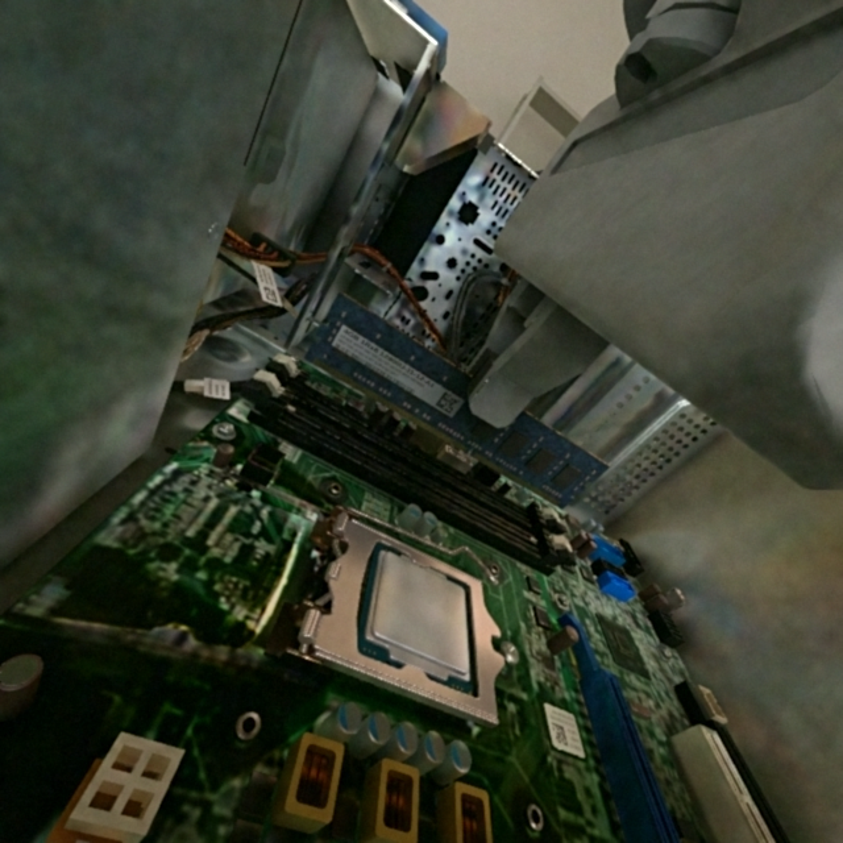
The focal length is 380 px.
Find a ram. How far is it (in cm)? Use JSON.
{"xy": [347, 345], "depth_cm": 14.2}
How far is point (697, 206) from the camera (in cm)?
6.1
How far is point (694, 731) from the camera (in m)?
0.136
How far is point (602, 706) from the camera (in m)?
0.128
